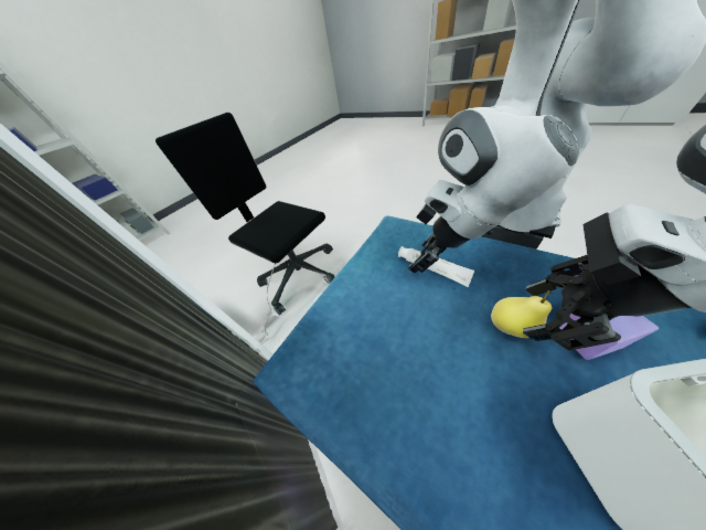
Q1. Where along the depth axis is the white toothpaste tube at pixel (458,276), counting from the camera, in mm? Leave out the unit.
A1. 511

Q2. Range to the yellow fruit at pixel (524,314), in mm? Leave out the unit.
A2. 354

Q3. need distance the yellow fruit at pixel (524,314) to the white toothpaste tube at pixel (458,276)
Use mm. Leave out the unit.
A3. 169

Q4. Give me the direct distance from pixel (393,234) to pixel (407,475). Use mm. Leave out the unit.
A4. 534

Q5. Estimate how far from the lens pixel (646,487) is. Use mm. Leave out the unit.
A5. 205

